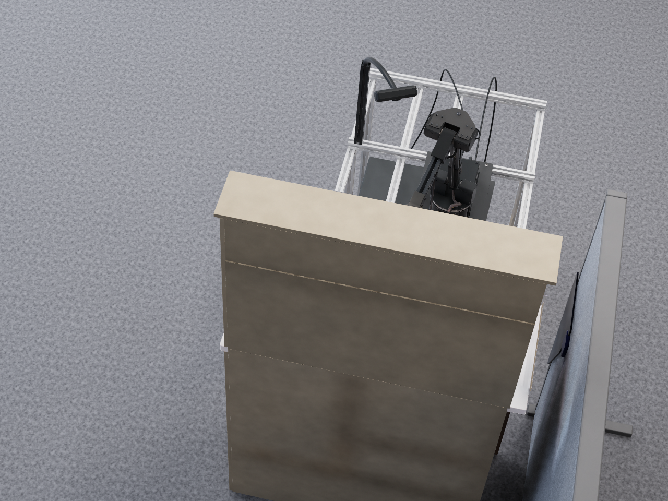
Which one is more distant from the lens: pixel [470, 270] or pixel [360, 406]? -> pixel [360, 406]
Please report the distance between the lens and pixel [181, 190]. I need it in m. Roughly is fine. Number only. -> 3.7
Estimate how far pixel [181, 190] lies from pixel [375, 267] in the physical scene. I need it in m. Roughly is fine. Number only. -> 1.6
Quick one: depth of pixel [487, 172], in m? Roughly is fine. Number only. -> 3.0
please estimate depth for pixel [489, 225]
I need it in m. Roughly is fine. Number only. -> 2.3
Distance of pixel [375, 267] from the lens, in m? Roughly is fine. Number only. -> 2.3
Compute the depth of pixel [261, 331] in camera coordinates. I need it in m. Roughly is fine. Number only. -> 2.5
